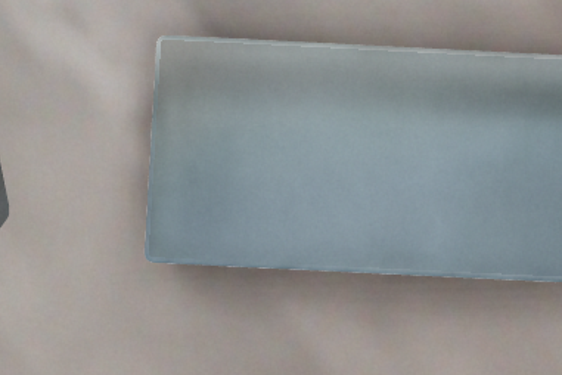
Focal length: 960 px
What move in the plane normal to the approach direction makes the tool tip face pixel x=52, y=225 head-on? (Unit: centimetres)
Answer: Left 4.8cm and down 3.4cm
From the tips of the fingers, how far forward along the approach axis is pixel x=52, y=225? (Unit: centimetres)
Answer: Roughly 4.4cm
